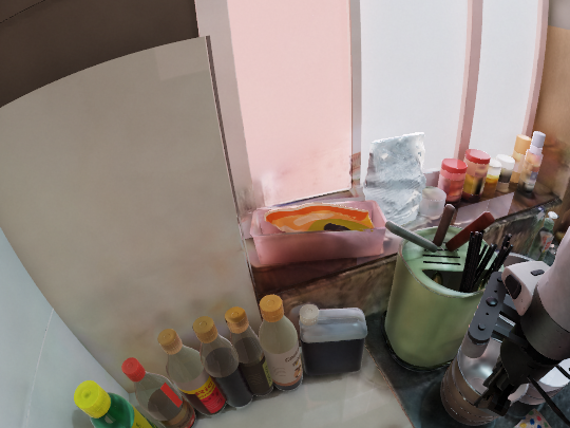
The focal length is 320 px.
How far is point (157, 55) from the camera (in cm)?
27.3
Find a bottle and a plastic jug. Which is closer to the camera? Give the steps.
Bottle: pixel (200, 390), depth ~ 47.6 cm
Plastic jug: pixel (334, 353), depth ~ 55.5 cm
Depths: 47.6 < 55.5
Closer to the camera: bottle
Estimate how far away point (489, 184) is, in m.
0.771
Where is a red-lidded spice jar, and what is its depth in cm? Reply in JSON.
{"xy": [452, 190], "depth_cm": 72.3}
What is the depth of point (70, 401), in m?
0.354
